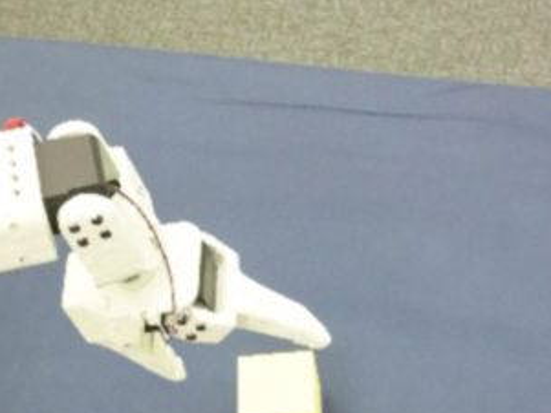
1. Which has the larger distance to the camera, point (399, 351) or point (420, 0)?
point (420, 0)
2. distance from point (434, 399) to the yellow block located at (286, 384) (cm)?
8.7
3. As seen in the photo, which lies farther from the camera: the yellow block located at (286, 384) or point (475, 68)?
point (475, 68)
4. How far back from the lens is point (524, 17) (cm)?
197.0
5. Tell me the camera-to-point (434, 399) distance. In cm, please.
76.4
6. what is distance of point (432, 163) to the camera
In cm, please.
86.9
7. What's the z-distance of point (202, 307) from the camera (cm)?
63.5
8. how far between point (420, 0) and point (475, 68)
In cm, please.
15.8
